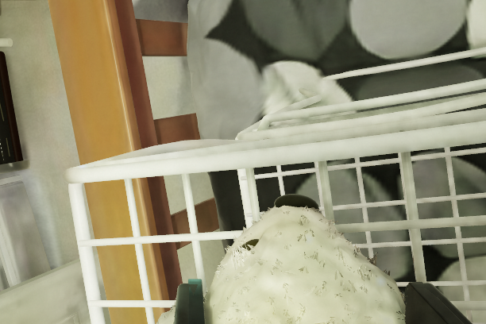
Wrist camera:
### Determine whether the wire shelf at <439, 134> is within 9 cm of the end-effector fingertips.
Yes

